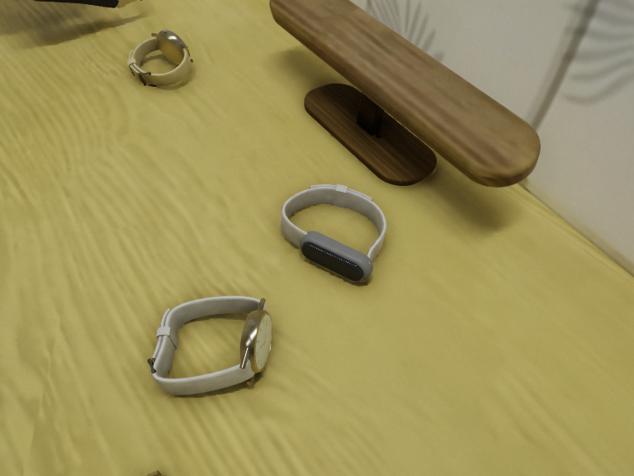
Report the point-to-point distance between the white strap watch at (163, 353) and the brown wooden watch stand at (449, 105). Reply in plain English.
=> Straight line: 233 mm.
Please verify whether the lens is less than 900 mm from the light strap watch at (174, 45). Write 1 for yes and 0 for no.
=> 1
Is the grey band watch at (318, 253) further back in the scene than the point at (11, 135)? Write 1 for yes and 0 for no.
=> 0
